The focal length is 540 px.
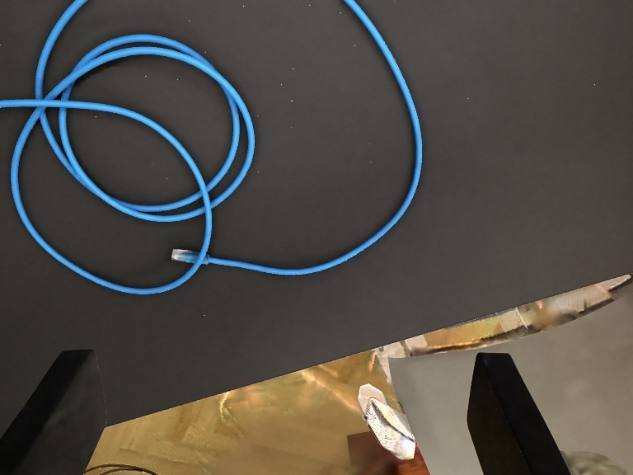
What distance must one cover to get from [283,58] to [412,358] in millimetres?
645

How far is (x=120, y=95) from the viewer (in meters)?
0.51

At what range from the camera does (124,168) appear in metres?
0.55

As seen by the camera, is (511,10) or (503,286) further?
(503,286)

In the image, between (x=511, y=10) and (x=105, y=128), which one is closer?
(x=511, y=10)

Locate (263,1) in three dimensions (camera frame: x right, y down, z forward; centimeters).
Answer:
(-4.7, -20.8, 47.7)

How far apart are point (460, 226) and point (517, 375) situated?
0.51 meters

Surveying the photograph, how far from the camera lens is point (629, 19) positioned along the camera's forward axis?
504 millimetres

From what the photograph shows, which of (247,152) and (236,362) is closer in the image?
(247,152)

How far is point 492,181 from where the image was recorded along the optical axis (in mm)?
581

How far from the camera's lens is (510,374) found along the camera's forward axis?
0.375 ft

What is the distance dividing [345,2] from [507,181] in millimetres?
254

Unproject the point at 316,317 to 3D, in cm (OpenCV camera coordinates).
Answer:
(0.1, 9.7, 66.1)

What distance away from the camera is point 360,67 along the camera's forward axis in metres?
0.51

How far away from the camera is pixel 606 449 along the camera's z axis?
822 mm

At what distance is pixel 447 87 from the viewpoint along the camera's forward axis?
0.53m

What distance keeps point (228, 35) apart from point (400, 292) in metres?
0.34

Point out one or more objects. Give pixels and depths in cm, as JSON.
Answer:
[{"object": "blue cable", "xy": [210, 70], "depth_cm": 48.4}]
